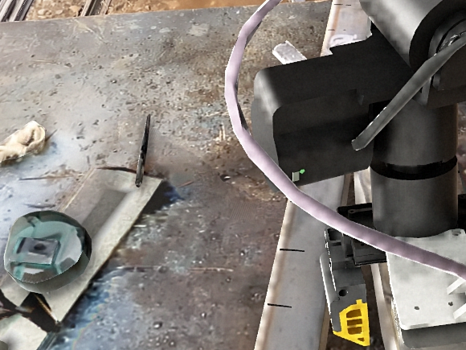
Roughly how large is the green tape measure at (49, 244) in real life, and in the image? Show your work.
True span ~ 7.7 cm
Edge pixels: (38, 293), (57, 211)
Span in pixels = sqrt((57 - 38)**2 + (293 - 211)**2) = 84 px
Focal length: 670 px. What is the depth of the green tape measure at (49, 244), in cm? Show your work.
Depth = focal length * true span / span in pixels = 670 * 7.7 / 84 = 61.4 cm
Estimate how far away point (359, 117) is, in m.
0.39
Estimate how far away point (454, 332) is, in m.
0.39
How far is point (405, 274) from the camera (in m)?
0.40
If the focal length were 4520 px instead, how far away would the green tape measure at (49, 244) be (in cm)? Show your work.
Depth = focal length * true span / span in pixels = 4520 * 7.7 / 84 = 414.3 cm
